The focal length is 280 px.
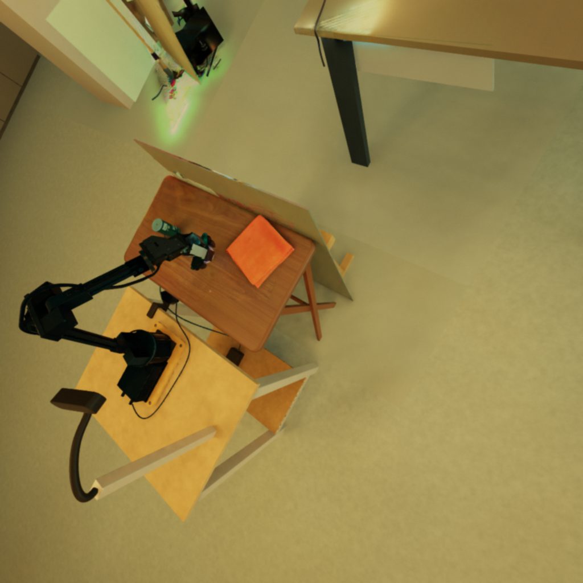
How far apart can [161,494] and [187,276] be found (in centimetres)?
61.4

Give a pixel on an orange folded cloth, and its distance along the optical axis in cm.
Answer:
(249, 257), 76.4 cm

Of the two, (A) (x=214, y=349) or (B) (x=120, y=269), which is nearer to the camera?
(B) (x=120, y=269)

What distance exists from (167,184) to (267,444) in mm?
1100

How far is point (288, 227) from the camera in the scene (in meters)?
0.75

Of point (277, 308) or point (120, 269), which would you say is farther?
point (277, 308)

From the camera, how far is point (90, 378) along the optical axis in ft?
3.07

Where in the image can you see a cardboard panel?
(191, 173)

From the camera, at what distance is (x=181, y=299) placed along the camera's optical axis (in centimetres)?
83.6

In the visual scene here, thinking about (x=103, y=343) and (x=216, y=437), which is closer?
(x=103, y=343)

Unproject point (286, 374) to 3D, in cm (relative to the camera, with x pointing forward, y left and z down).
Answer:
(99.9, 2.0, 29.9)

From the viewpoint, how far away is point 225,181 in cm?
67.9

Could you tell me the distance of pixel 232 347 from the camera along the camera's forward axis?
1.39 meters

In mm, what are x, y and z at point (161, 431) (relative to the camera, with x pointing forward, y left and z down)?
(799, 375, 405)

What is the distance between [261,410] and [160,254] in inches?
37.67

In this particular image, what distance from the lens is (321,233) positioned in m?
0.76

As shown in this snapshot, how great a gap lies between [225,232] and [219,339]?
2.489 ft

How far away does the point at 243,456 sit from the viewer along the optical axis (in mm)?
1007

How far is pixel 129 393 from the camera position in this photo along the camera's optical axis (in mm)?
790
